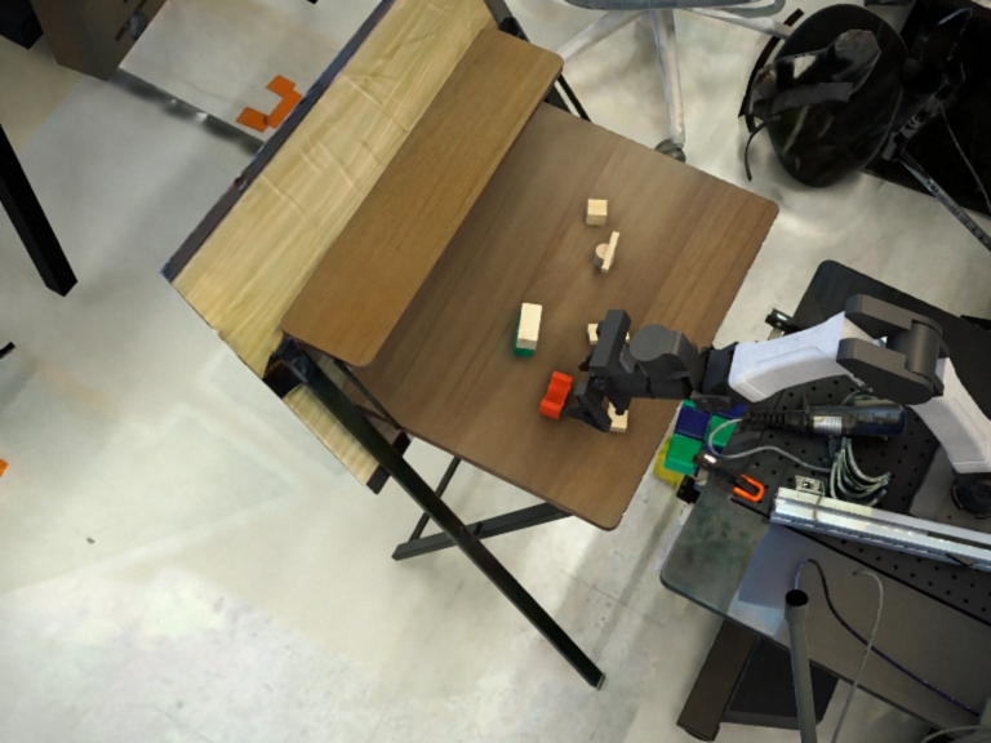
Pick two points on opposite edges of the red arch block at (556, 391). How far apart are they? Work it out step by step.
Physical size: about 6.6 cm
Edge pixels: (547, 415), (564, 374)
Size in pixels = sqrt((564 - 547)^2 + (415 - 374)^2) = 44 px
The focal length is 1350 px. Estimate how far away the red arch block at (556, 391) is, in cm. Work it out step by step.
Depth = focal length * physical size / size in pixels = 1350 * 6.6 / 44 = 202.5 cm
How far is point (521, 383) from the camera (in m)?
2.011
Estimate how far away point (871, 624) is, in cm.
183.0
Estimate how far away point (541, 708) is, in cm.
248.6
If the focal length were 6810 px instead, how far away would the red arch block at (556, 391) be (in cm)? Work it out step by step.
Depth = focal length * physical size / size in pixels = 6810 * 6.6 / 44 = 1021.5 cm
